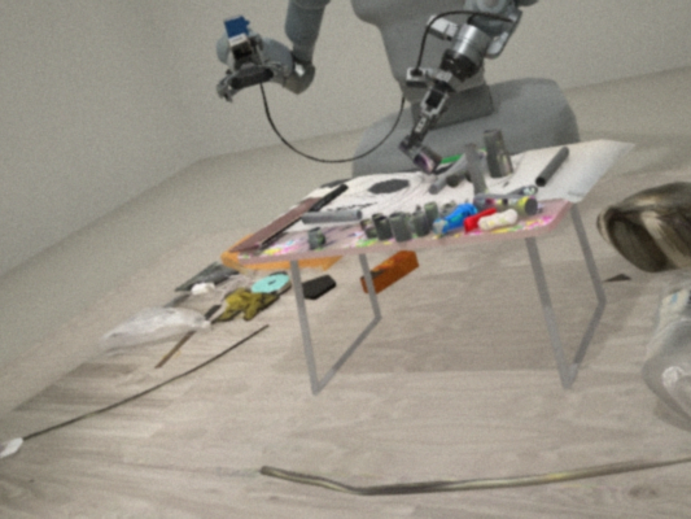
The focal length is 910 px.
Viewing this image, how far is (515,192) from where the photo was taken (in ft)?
4.695

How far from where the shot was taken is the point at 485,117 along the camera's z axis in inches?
87.71

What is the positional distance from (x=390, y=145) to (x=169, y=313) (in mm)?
683

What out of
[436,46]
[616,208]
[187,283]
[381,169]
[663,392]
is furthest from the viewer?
[187,283]

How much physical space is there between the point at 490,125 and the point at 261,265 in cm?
74.5

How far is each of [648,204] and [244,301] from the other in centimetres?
100.4

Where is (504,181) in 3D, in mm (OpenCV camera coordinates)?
(278, -137, 1587)

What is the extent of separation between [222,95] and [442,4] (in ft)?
1.798

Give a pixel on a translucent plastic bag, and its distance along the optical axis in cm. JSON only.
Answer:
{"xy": [149, 328], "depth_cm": 220.6}

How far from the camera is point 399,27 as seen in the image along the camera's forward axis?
2.043 meters

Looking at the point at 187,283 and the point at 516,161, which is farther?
the point at 187,283

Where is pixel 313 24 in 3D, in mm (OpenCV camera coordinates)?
(-78, -563, 2179)

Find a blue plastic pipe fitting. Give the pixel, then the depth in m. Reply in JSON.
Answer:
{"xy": [460, 217], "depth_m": 1.415}

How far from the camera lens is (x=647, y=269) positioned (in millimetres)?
1759

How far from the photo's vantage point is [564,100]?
7.381 ft

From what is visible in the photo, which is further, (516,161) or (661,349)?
(516,161)

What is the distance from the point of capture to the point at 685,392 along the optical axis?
4.029 ft

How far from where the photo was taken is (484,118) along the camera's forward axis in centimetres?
222.2

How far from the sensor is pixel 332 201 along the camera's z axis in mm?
1792
